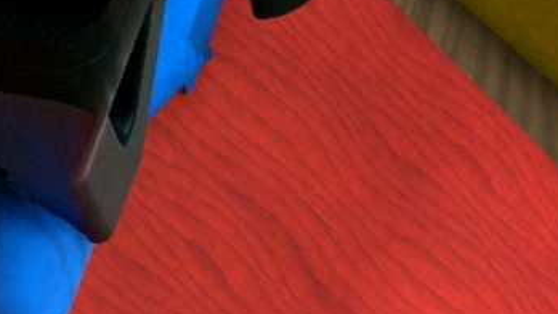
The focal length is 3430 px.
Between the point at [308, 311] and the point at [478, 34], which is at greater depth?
the point at [478, 34]
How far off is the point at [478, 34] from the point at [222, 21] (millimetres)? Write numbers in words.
two hundred eighteen millimetres
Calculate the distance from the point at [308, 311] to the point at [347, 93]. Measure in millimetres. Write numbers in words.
sixty millimetres
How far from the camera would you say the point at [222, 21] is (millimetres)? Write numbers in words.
eight hundred fifteen millimetres
